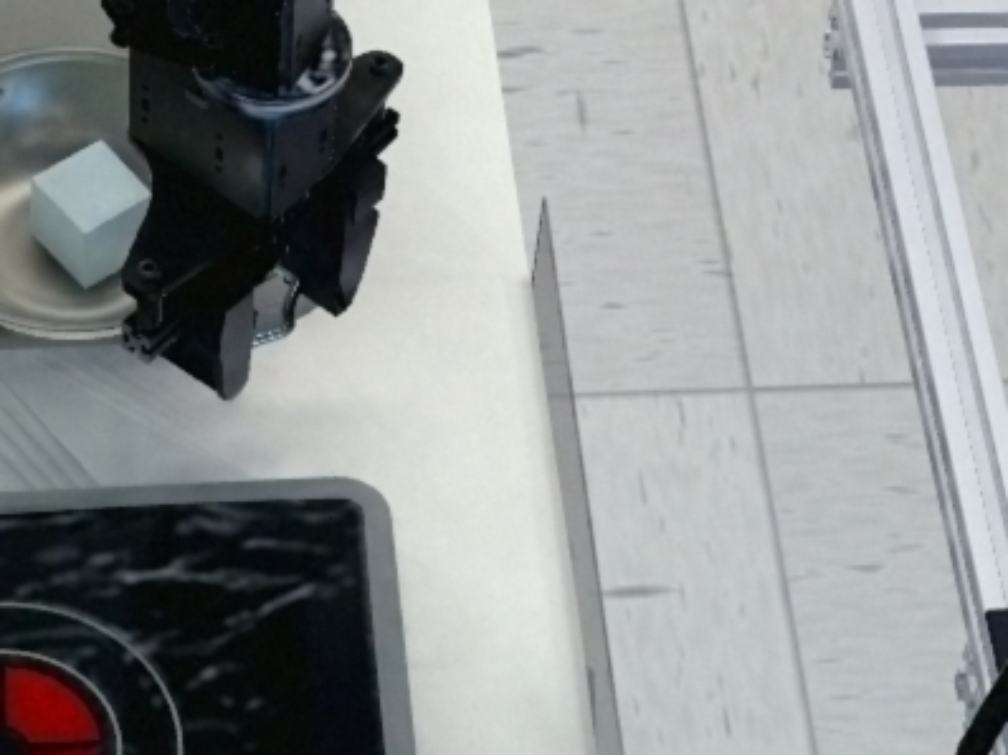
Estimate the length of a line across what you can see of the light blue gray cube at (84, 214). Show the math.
Actual size ≈ 3.2 cm
Endpoints: (48, 248), (131, 171)
Size in the image = √((131 − 48)² + (248 − 171)²) = 113 px
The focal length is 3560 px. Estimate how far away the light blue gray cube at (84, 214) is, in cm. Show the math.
Distance from the camera = focal length × actual size / size in the image = 3560 × 3.2 / 113 = 100.8 cm
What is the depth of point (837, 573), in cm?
178.2
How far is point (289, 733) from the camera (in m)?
0.904
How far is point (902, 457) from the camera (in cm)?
182.7
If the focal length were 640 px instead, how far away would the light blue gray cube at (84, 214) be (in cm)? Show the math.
Distance from the camera = focal length × actual size / size in the image = 640 × 3.2 / 113 = 18.1 cm
